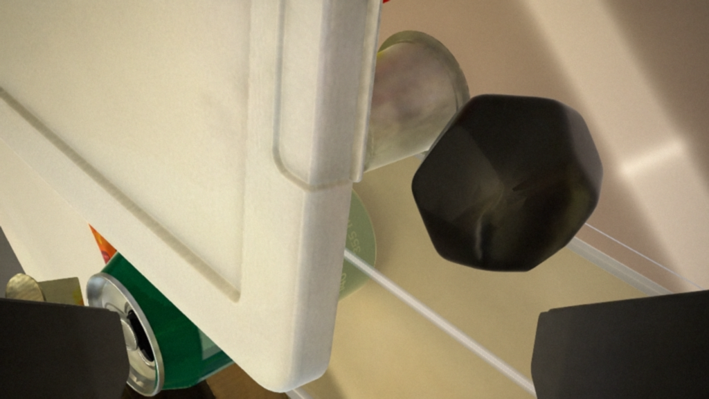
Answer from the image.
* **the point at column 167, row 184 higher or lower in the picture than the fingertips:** Higher
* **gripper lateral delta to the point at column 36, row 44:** Left 104 mm
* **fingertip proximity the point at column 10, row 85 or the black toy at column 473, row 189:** The black toy at column 473, row 189
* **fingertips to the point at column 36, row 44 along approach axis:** 172 mm
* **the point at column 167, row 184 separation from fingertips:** 126 mm
